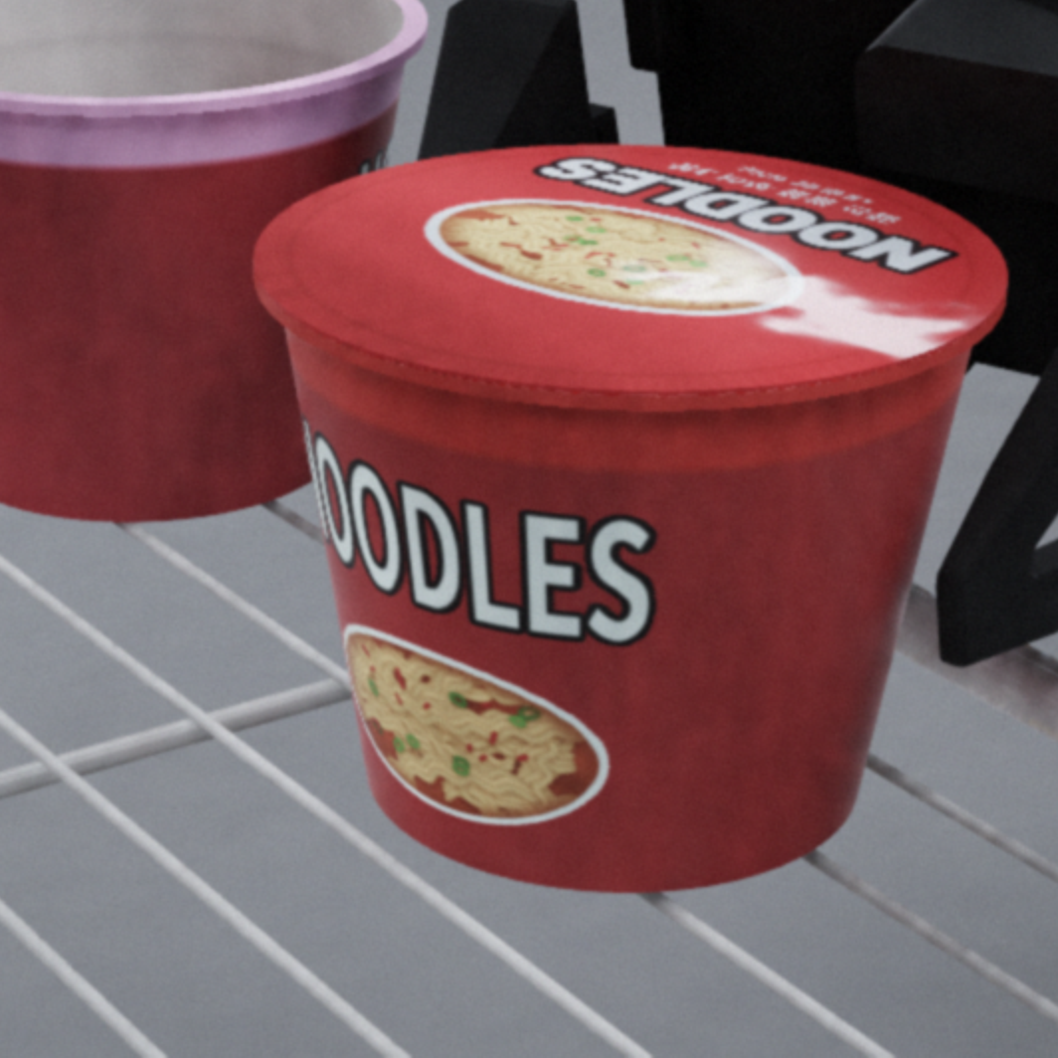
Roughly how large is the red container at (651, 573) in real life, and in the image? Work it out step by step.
Actual size ≈ 7.5 cm
Edges: (320, 519), (928, 519)
Size in the image = 928 - 320 = 608 px
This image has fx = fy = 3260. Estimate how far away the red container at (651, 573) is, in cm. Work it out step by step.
Depth = focal length * actual size / size in the image = 3260 * 7.5 / 608 = 40.2 cm
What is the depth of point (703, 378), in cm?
36.8
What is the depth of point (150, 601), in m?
1.88
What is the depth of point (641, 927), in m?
1.55
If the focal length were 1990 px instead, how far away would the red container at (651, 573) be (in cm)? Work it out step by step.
Depth = focal length * actual size / size in the image = 1990 * 7.5 / 608 = 24.5 cm
